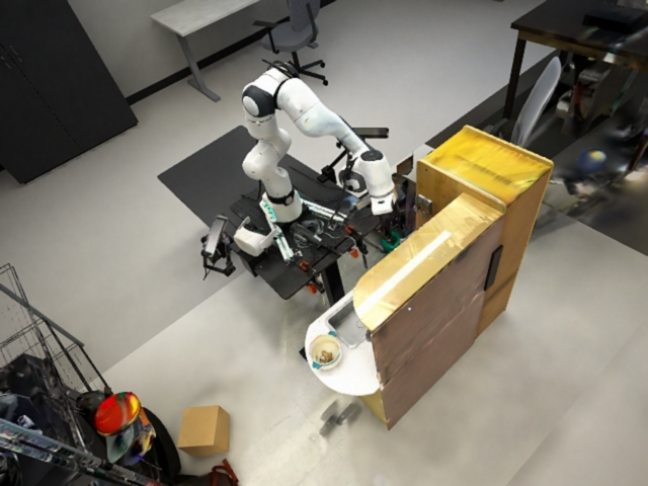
[request] Under 4 m from the camera, the spot at (306, 485)?
[reply] yes
[request] Under 0.8 m from the camera, the spot at (483, 216)?
[reply] no
[request] Under 0.7 m from the camera, the white bowl at (314, 350)?
[reply] no
[request] Under 3 m from the camera, the chair at (541, 101)?
[reply] yes
[request] Under 3.1 m from the camera, the tan cube at (200, 427)?
[reply] yes
[request] Under 3 m from the camera, the red plate at (125, 407)?
[reply] yes
